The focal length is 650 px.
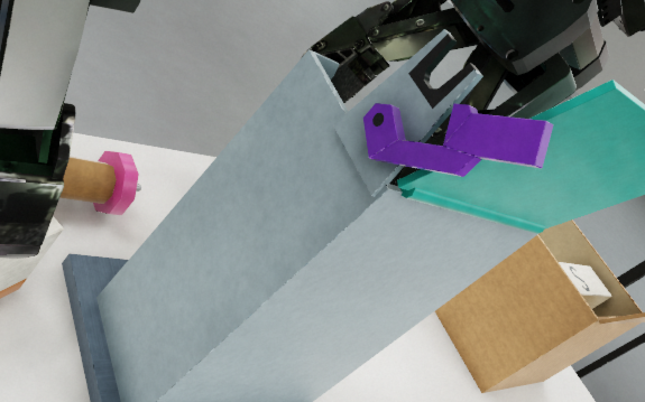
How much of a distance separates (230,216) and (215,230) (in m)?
0.014

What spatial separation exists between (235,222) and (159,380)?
0.106m

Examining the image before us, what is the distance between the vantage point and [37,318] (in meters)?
0.410

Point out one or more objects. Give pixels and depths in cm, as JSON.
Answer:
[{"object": "end disc", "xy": [125, 178], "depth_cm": 48.4}, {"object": "dispenser box", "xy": [182, 396], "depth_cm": 38.0}]

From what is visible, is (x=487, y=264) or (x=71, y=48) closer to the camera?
(x=71, y=48)

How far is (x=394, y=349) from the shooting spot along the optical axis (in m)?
0.662

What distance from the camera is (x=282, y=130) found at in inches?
13.13

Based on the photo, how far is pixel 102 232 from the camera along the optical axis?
0.497 m

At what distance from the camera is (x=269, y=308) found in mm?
330

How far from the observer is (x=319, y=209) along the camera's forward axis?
0.307m

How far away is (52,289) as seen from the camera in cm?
43.2

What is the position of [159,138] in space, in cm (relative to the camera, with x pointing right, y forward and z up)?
(-51.1, 203.2, 19.7)

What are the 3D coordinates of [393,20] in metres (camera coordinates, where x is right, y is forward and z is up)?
(0.039, 0.361, 0.099)

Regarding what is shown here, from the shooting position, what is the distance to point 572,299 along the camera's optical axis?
2.199 feet

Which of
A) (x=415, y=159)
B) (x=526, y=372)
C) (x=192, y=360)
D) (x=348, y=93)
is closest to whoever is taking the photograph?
(x=415, y=159)

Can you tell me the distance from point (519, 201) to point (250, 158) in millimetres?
139

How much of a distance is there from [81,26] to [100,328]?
29.7 centimetres

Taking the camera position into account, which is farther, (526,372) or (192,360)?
(526,372)
